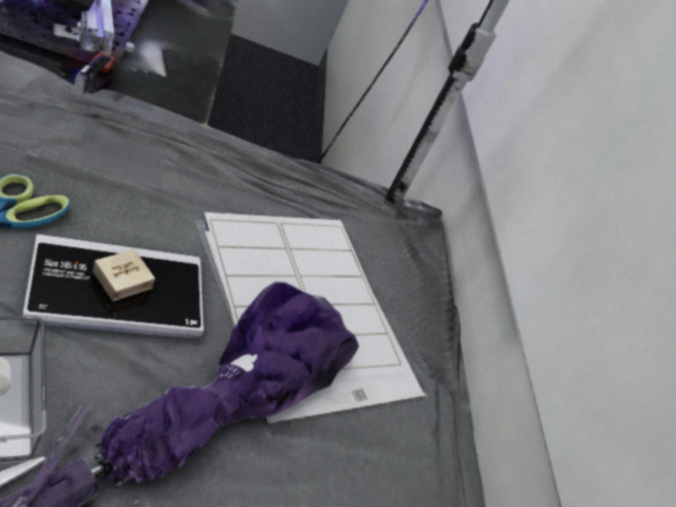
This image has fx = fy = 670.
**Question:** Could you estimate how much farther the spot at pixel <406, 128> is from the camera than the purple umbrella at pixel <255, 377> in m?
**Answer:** 0.778 m

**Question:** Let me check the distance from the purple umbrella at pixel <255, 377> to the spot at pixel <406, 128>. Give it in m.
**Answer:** 0.911 m

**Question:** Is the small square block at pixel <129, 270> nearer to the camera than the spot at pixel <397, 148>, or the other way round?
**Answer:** the small square block at pixel <129, 270>

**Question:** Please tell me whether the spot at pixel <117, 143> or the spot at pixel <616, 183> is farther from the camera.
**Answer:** the spot at pixel <117, 143>

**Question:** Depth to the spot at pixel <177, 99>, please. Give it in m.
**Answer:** 1.093 m

